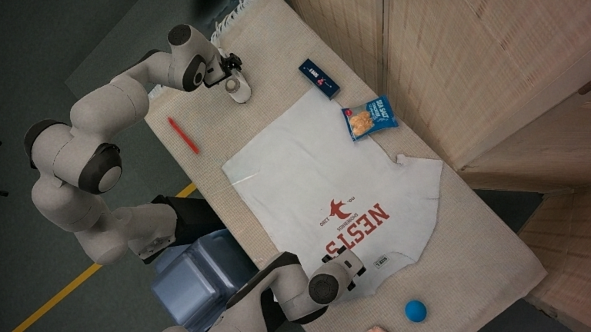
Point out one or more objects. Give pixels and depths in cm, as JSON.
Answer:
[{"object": "blue snack bag", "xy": [378, 109], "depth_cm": 126.6}, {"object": "white handheld appliance", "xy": [240, 91], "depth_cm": 136.0}, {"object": "blue ball", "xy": [412, 307], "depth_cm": 115.3}, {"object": "dark blue box", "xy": [311, 73], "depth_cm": 134.6}]

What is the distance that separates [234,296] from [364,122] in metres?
0.71

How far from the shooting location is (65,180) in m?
0.86

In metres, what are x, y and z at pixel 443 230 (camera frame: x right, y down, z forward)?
(0.470, 0.206, 1.212)

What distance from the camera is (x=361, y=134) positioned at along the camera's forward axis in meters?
1.27

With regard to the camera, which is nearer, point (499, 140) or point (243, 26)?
point (499, 140)

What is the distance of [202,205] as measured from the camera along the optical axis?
1.69m

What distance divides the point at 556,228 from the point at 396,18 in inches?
40.50

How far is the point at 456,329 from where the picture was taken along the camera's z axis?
116.9 cm

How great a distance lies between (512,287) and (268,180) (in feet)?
2.75

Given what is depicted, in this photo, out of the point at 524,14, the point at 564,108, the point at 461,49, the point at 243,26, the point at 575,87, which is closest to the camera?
the point at 575,87

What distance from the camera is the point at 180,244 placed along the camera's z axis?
1.56 meters

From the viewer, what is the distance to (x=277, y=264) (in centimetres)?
93.9

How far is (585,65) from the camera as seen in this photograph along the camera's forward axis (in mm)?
413

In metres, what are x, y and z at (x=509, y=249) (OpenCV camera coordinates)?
(0.650, 0.253, 1.160)

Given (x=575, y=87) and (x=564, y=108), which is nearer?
(x=575, y=87)

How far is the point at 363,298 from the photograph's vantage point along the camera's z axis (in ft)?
4.09

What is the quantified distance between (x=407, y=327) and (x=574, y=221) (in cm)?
70.7
